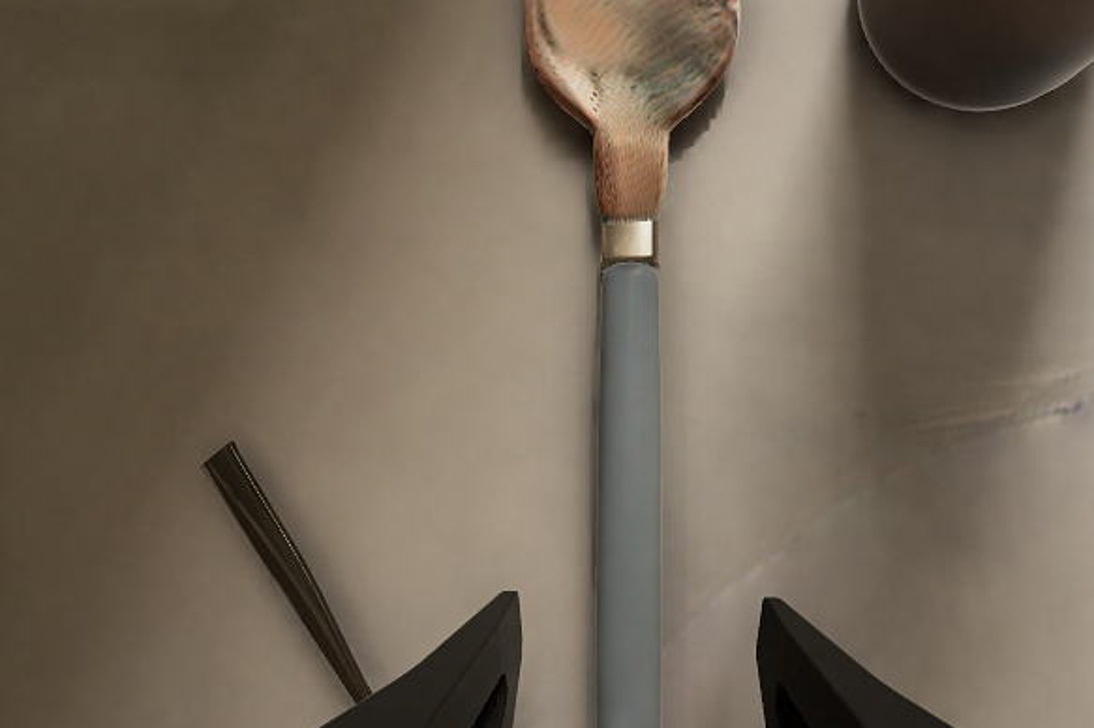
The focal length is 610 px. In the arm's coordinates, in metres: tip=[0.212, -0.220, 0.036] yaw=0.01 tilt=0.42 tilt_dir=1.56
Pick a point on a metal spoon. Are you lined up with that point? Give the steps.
Metal spoon: at (244, 492)
Going straight down, the gripper lands at: (636, 585)
Offset right in the picture ≈ -0.098 m
Offset up in the picture ≈ 0.019 m
Picture right, in the arm's axes = (cos(yaw), sin(yaw)) = (cos(0.01), sin(0.01)) = (1.000, 0.010)
Picture up, in the arm's axes = (-sin(yaw), cos(yaw)) = (-0.010, 1.000)
Move = offset right × picture right + offset up × picture up = -0.098 × (1.000, 0.010) + 0.019 × (-0.010, 1.000) = (-0.098, 0.018) m
Goal = tip + move = (0.212, -0.220) + (-0.098, 0.018) = (0.114, -0.202) m
Distance to move = √((-0.098)² + 0.018²) = 0.100 m
Lined up (within 0.02 m)? 0.100 ≥ 0.02, so no
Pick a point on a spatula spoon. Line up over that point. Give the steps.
Spatula spoon: at (655, 64)
Going straight down, the gripper lands at: (636, 585)
Offset right in the picture ≈ 0.004 m
Offset up in the picture ≈ 0.123 m
Picture right, in the arm's axes = (cos(yaw), sin(yaw)) = (cos(0.01), sin(0.01)) = (1.000, 0.010)
Picture up, in the arm's axes = (-sin(yaw), cos(yaw)) = (-0.010, 1.000)
Move = offset right × picture right + offset up × picture up = 0.004 × (1.000, 0.010) + 0.123 × (-0.010, 1.000) = (0.003, 0.123) m
Goal = tip + move = (0.212, -0.220) + (0.003, 0.123) = (0.215, -0.097) m
Distance to move = √(0.003² + 0.123²) = 0.123 m
Already lined up (within 0.02 m)? 0.123 ≥ 0.02, so no
